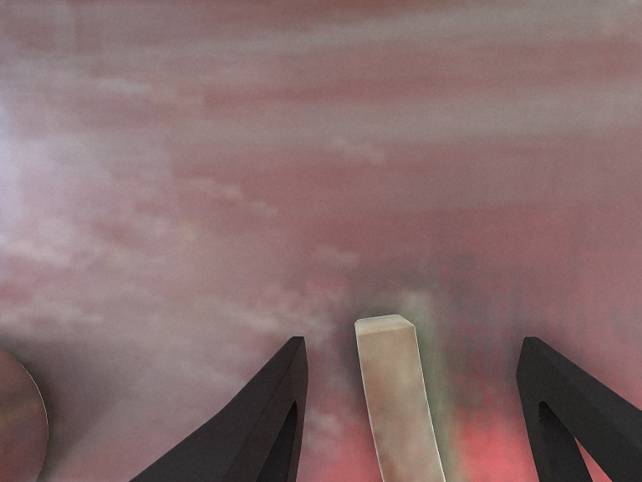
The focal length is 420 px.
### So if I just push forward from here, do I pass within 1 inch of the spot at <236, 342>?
No

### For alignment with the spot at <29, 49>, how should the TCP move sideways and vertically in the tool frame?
4.7 inches to the left, 2.5 inches up

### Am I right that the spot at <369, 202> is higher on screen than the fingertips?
Yes

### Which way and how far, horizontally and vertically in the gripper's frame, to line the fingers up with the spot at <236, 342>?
2.0 inches to the left, 0.4 inches down

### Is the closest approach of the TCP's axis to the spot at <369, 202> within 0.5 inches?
No

